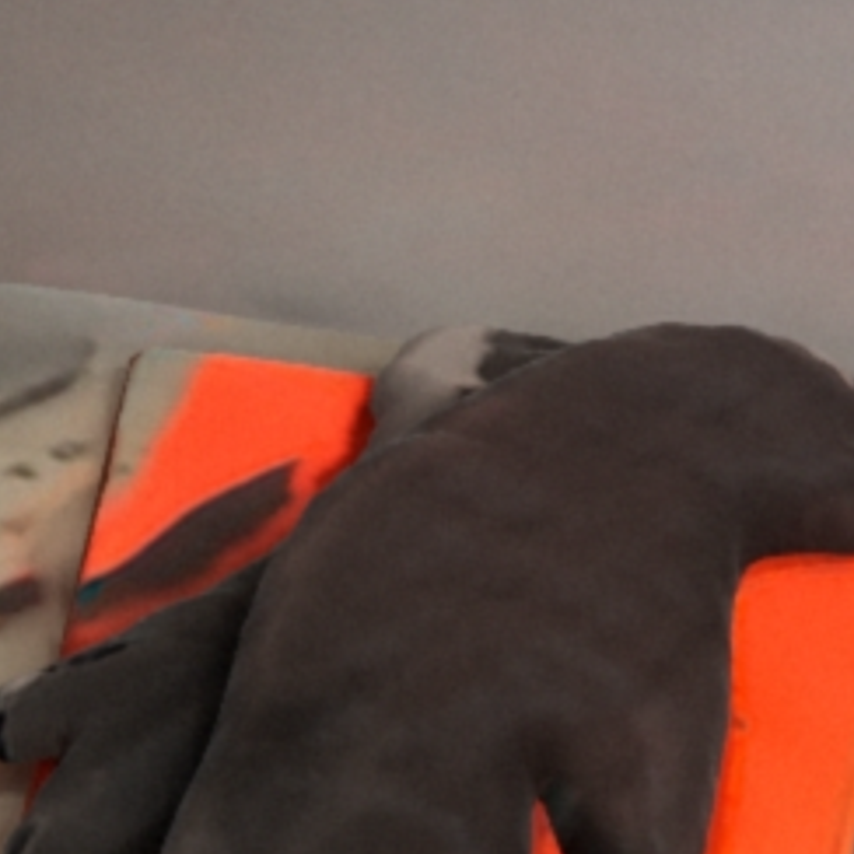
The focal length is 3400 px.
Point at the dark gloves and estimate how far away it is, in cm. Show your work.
Position in the image: (642, 474)
Edge pixels: (273, 556), (713, 806)
Span in pixels = sqrt((713 - 273)^2 + (806 - 556)^2) = 506 px
Real span: about 12.1 cm
Distance from the camera = focal length * real span / span in pixels = 3400 * 12.1 / 506 = 81.3 cm
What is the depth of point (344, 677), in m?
0.781
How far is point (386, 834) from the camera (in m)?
0.756
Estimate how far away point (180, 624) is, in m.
0.827
